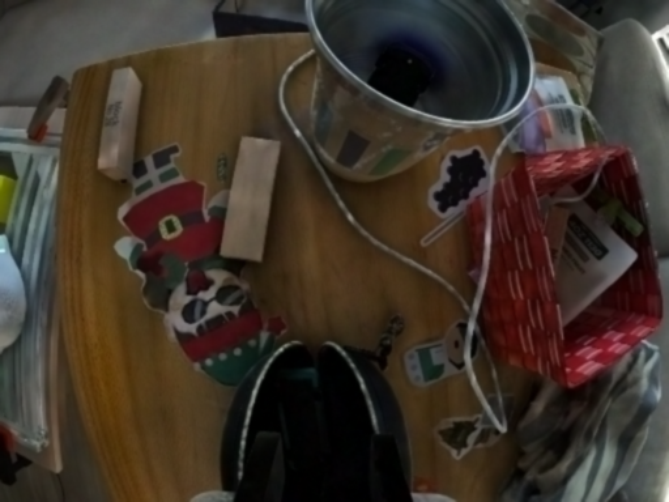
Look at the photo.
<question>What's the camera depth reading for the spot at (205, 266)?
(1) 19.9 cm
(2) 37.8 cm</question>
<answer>1</answer>
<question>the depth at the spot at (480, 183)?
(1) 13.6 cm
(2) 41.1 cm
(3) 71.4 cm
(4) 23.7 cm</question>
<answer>4</answer>
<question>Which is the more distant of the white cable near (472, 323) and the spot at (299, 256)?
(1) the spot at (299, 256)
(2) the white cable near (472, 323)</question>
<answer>1</answer>
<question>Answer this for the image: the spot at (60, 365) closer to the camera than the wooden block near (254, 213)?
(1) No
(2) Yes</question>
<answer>1</answer>
